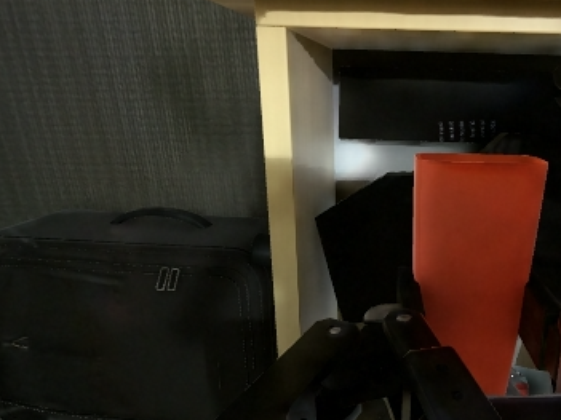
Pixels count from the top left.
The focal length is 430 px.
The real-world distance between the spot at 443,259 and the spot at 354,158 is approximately 13.4 cm.
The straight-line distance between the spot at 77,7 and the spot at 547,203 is 92.8 cm.
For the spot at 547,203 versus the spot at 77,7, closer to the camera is the spot at 547,203.
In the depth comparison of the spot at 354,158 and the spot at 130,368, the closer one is the spot at 354,158.
